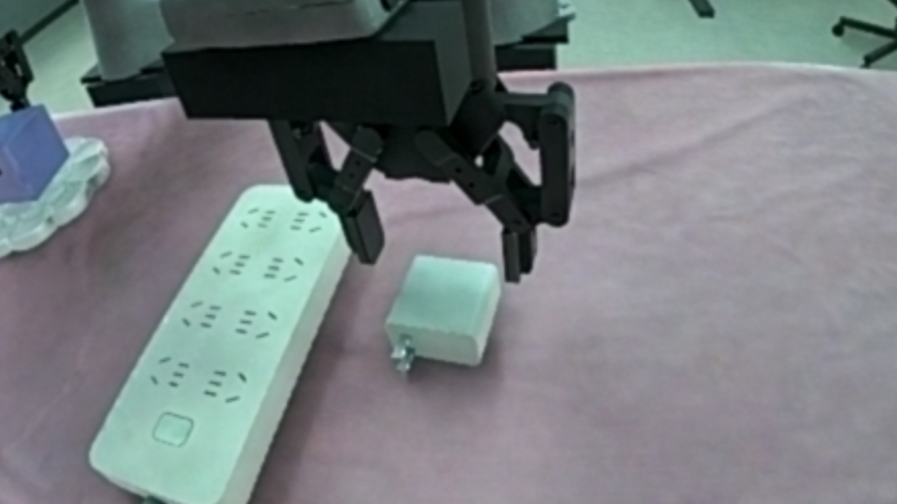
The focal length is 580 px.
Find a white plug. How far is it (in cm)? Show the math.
Pixel: (422, 313)
Edge pixels: (395, 303), (489, 330)
Size in the image = √((489 - 395)² + (330 - 303)²) = 98 px
Physical size ≈ 5.3 cm
Depth = focal length × physical size / size in the image = 580 × 5.3 / 98 = 31.4 cm
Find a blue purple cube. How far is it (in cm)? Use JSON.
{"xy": [23, 171], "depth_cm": 43.7}
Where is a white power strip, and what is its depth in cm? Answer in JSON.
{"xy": [249, 328], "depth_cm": 30.5}
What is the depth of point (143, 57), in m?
0.68
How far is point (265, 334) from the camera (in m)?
0.30
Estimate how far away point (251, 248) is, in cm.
35.4
